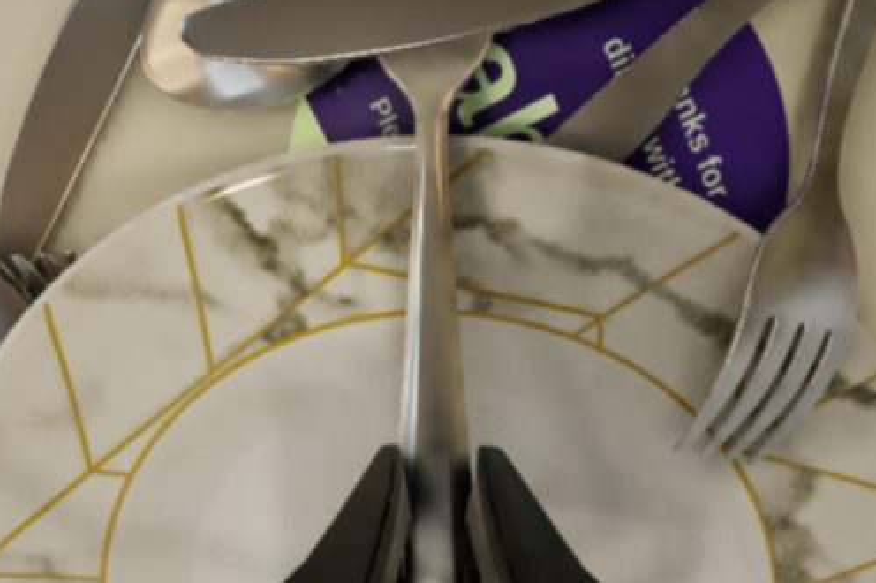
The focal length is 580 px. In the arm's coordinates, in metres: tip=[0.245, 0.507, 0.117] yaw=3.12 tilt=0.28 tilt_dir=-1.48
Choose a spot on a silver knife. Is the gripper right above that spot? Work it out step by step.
Silver knife: pixel (677, 66)
Where the gripper would land: (440, 376)
Gap right in the image ≈ 0.051 m
Gap up in the image ≈ 0.072 m
Image right, in the arm's axes = (cos(yaw), sin(yaw)) = (cos(3.12), sin(3.12)) = (-1.000, 0.022)
Image up, in the arm's axes = (-sin(yaw), cos(yaw)) = (-0.022, -1.000)
Move = gap right × image right + gap up × image up = 0.051 × (-1.000, 0.022) + 0.072 × (-0.022, -1.000) = (-0.053, -0.071) m
New position = tip + move = (0.245, 0.507) + (-0.053, -0.071) = (0.192, 0.436) m
Length of the move = √((-0.053)² + (-0.071)²) = 0.089 m
Lined up (within 0.02 m)? 0.089 ≥ 0.02, so no
